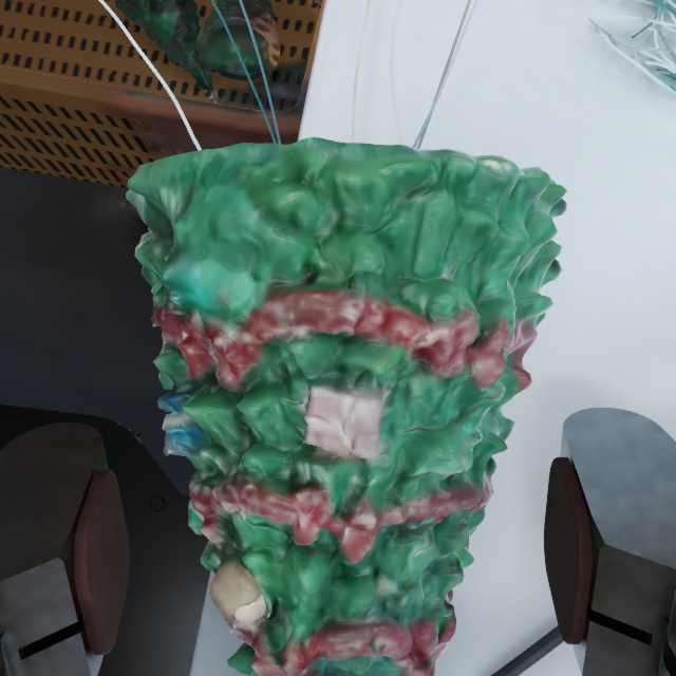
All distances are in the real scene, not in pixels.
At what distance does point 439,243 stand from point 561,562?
0.07 m

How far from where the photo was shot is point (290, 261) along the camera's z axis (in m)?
0.15

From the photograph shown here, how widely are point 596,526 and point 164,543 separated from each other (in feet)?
1.96

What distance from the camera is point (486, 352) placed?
0.509 feet

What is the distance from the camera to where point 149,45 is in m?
1.08

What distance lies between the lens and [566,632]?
0.480ft

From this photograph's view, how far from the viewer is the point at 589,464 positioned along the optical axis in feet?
0.50

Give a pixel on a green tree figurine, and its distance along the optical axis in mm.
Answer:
(377,346), 146 mm

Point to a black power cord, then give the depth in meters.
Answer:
[537,655], 0.214 meters

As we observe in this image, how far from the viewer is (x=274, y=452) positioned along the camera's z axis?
6.32 inches

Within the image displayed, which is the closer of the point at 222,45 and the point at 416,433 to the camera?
the point at 416,433

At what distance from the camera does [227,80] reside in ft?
3.50

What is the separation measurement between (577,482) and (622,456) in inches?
0.48

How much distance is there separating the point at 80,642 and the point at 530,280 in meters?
0.12

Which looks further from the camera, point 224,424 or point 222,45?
point 222,45

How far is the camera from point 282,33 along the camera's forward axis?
108.3 centimetres

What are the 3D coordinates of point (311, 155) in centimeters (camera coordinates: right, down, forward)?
(-0.5, -3.4, 14.3)

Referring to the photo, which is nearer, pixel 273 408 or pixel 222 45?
pixel 273 408

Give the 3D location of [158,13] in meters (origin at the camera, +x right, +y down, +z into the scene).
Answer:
(-0.233, -0.423, 1.010)
